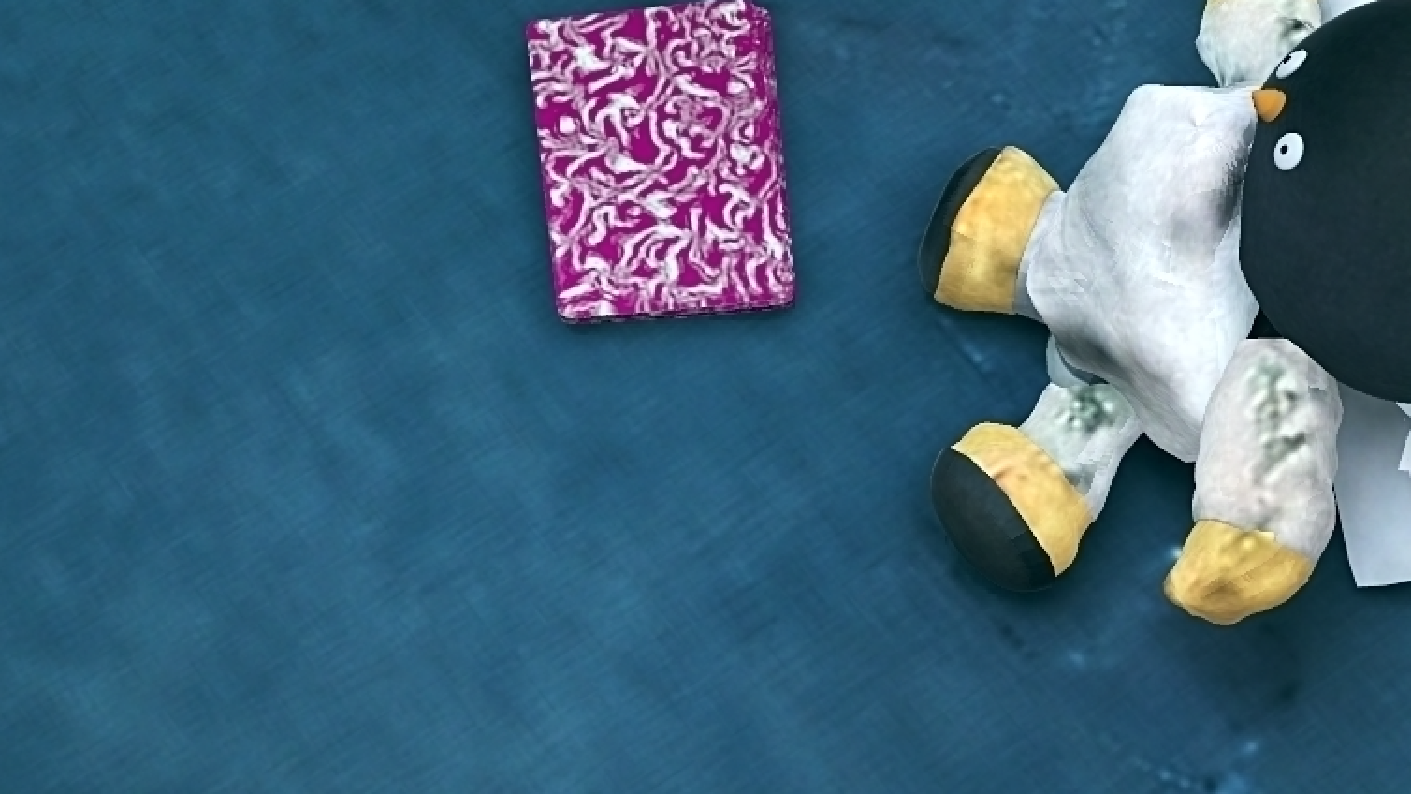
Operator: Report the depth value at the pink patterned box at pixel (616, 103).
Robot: It's roughly 1.122 m from the lens.
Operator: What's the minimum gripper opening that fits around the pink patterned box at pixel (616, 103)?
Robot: Roughly 0.057 m.
